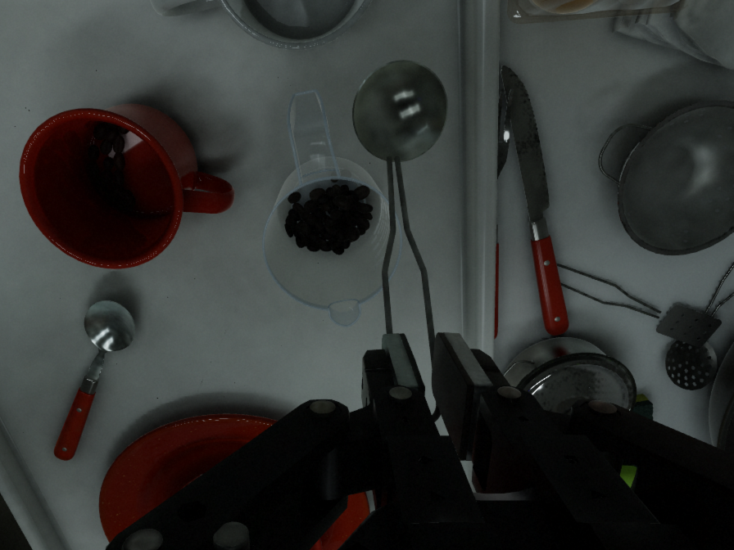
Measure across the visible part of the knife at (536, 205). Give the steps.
Physical size ≈ 20.1 cm
Edge pixels: (514, 73), (559, 334)
Apparent size = √((559 - 514)² + (334 - 73)²) = 265 px
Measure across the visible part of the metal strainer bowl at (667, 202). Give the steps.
Physical size ≈ 9.1 cm
Edge pixels: (666, 118), (666, 255)
Apparent size = 255 - 118 = 137 px
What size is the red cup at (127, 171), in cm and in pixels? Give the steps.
Physical size ≈ 10.8 cm
Edge pixels: (39, 229), (185, 133)
Apparent size = √((185 - 39)² + (229 - 133)²) = 175 px
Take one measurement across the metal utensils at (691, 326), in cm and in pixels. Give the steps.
Physical size ≈ 4.2 cm
Edge pixels: (665, 317), (712, 334)
Apparent size = √((712 - 665)² + (334 - 317)²) = 50 px
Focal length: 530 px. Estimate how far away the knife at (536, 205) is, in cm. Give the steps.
Depth = focal length · physical size / apparent size = 530 · 20.1 / 265 = 40.2 cm
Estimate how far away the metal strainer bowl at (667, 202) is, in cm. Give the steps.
Depth = focal length · physical size / apparent size = 530 · 9.1 / 137 = 35.2 cm
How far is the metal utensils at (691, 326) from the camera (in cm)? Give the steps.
Depth = focal length · physical size / apparent size = 530 · 4.2 / 50 = 44.5 cm
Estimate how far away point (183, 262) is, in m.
0.406
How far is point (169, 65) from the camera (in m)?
0.341
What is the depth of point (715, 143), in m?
0.359
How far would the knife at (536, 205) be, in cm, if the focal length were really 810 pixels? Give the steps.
Depth = focal length · physical size / apparent size = 810 · 20.1 / 265 = 61.4 cm
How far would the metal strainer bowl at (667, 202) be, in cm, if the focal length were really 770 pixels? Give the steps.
Depth = focal length · physical size / apparent size = 770 · 9.1 / 137 = 51.1 cm
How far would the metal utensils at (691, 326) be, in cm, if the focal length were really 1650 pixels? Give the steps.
Depth = focal length · physical size / apparent size = 1650 · 4.2 / 50 = 138.6 cm
